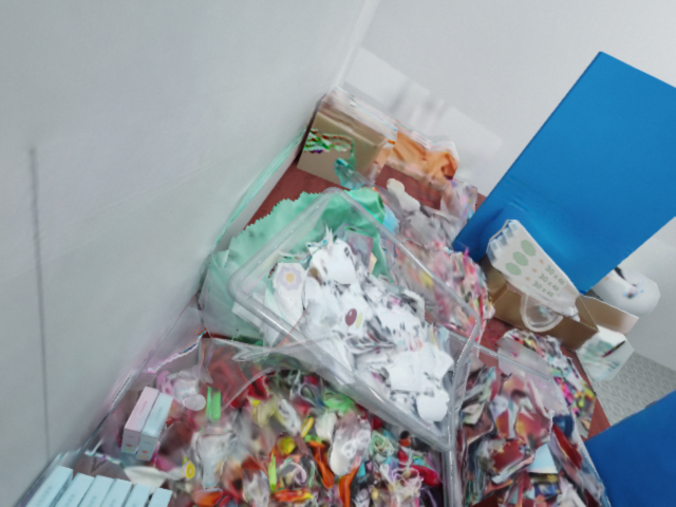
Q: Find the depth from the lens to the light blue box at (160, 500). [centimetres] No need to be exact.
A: 45cm
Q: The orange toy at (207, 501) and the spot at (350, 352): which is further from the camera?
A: the spot at (350, 352)
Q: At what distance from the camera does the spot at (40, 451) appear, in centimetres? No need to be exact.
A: 40cm
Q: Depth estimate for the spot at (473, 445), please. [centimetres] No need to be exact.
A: 66cm
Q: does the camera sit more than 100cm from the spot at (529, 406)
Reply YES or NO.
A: NO
